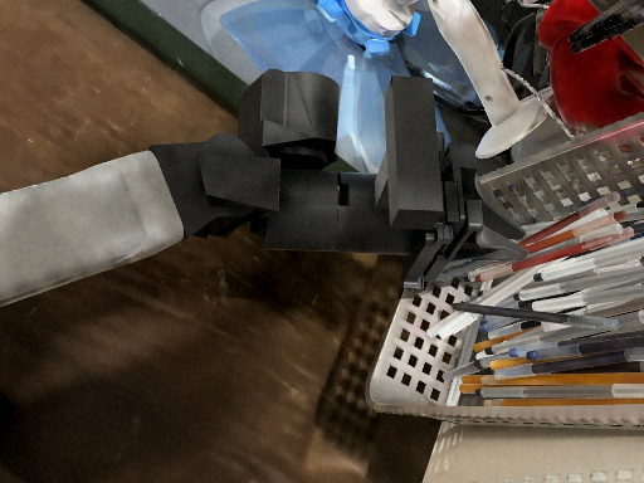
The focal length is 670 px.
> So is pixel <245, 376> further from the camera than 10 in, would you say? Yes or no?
yes
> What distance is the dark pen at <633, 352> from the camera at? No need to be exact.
16 in
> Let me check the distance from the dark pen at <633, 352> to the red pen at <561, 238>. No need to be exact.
5 in
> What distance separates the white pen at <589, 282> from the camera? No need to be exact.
19 in
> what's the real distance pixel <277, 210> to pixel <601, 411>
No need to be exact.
8 in
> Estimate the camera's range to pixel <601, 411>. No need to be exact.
13 in
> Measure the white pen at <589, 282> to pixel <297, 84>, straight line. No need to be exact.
10 in
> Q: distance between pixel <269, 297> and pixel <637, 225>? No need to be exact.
12 in
